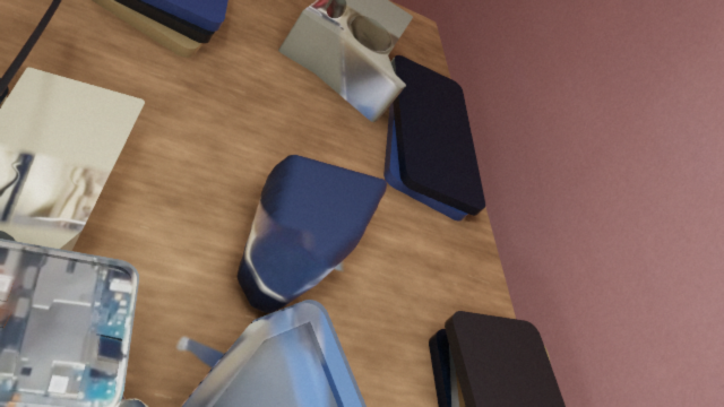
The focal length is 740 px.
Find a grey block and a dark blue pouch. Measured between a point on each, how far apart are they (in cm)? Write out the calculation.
Grey block: pixel (345, 28), depth ≈ 53.4 cm
Dark blue pouch: pixel (303, 205), depth ≈ 38.9 cm
Gap in the image plane ≈ 12.9 cm
Depth gap = 53.4 - 38.9 = 14.5 cm
Total distance = sqrt(gap in the image plane^2 + depth gap^2) = sqrt(12.9^2 + 14.5^2) = 19.4 cm
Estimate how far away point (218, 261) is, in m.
0.394
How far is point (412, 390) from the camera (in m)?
0.412
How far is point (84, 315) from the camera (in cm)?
27.2
